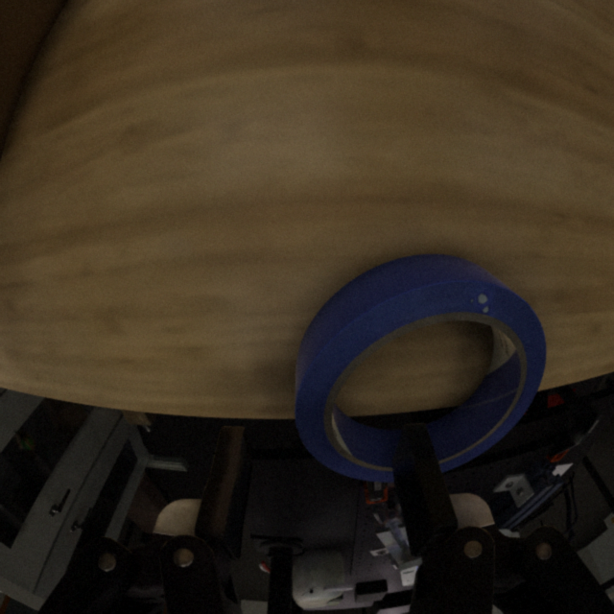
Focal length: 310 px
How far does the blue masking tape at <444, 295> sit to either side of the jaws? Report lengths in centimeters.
About 3.4 cm to the right.
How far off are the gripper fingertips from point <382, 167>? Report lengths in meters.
About 0.090 m.
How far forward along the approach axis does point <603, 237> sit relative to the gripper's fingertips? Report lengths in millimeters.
Point <603, 237>: 35 mm.
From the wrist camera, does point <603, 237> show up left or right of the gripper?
right
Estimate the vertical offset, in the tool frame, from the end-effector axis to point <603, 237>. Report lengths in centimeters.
Go 6.8 cm up.
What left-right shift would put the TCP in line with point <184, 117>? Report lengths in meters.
Roughly 0.045 m to the left for point <184, 117>.
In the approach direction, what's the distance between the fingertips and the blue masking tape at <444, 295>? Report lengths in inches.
Something like 0.4 in.
